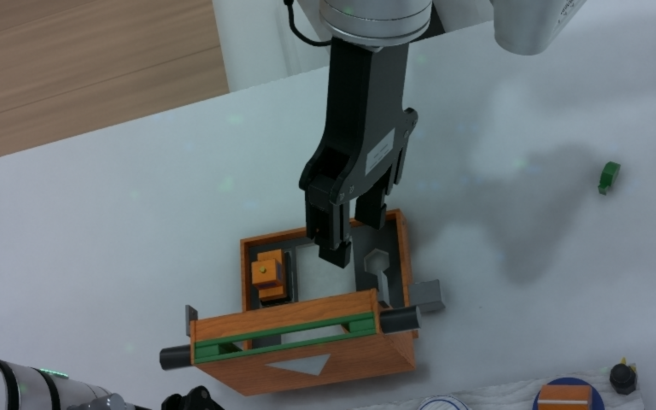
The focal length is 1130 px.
The camera is separated from the point at x=347, y=252 by 643 mm.
The range from the camera to the penguin at x=618, y=374 is 633 mm.
The depth of the point at x=395, y=256 exceeds that of the point at x=328, y=310 by 109 mm.
